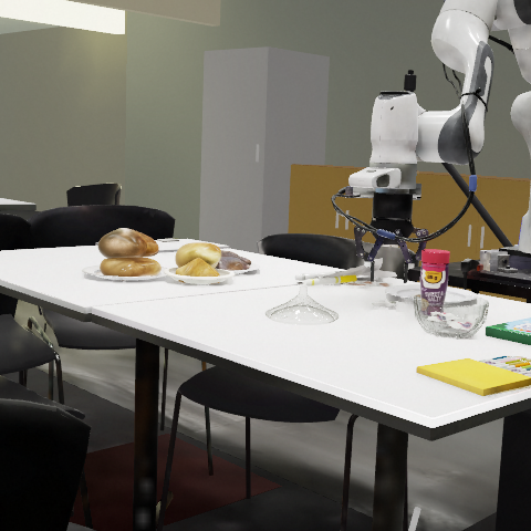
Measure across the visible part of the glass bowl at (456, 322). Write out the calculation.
True size ≈ 11.5 cm
Opposite edges: (415, 312), (486, 318)
Size in pixels = √((486 - 415)² + (318 - 312)²) = 71 px
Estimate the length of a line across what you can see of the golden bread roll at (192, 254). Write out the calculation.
True size ≈ 10.0 cm
Opposite edges: (175, 254), (221, 255)
Size in pixels = √((221 - 175)² + (255 - 254)²) = 46 px
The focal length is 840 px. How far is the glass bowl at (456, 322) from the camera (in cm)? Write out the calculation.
Distance = focal length × true size / size in pixels = 840 × 11.5 / 71 = 136.1 cm
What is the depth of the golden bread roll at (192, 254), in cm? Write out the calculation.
Distance = focal length × true size / size in pixels = 840 × 10.0 / 46 = 182.6 cm
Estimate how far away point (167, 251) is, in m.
2.208
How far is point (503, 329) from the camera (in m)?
1.362
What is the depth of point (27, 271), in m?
1.791
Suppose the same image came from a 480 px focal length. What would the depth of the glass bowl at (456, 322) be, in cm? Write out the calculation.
Distance = focal length × true size / size in pixels = 480 × 11.5 / 71 = 77.7 cm
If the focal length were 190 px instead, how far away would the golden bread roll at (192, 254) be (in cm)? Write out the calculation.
Distance = focal length × true size / size in pixels = 190 × 10.0 / 46 = 41.3 cm
